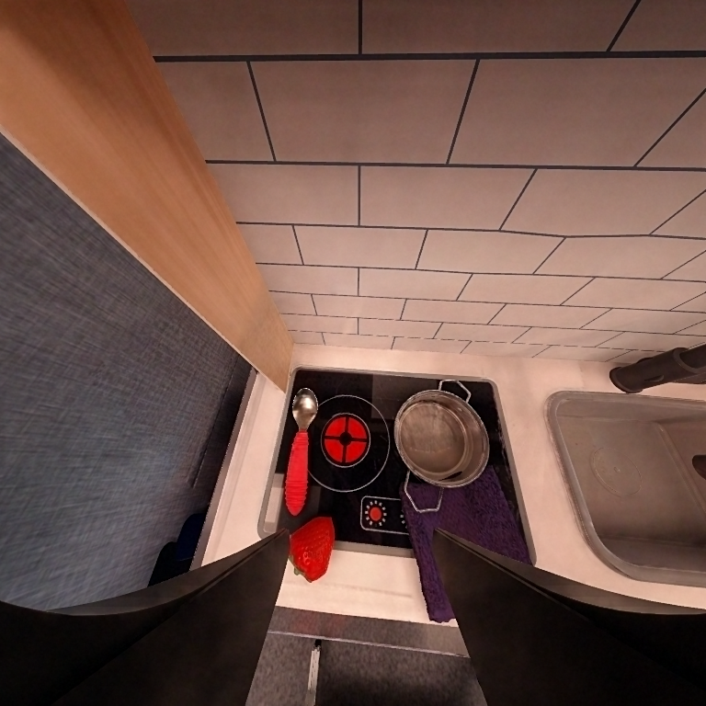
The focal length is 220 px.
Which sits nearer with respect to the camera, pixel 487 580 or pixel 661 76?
pixel 487 580

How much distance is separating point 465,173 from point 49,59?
0.558ft

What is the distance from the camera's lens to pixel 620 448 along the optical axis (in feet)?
1.034

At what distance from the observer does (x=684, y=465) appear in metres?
0.300

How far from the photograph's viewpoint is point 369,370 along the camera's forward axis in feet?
0.995

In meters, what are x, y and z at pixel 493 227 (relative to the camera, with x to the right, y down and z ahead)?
(0.098, -0.088, 0.153)

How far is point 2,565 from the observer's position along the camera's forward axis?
0.144m

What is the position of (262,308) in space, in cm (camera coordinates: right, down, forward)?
(-9.0, -4.4, 21.7)

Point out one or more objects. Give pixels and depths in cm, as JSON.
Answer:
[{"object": "silver metal pot", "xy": [461, 440], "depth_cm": 25.9}, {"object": "red strawberry", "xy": [313, 563], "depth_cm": 18.4}]

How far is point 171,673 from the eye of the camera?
3.8cm

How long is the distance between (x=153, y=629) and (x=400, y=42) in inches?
7.32

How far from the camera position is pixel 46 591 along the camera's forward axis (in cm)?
16.6

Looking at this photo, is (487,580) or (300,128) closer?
(487,580)

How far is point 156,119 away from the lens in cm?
10.1

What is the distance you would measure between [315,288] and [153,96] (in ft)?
0.466

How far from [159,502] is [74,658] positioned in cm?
33.2

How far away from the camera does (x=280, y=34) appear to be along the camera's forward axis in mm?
90

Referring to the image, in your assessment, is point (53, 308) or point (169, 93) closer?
point (169, 93)
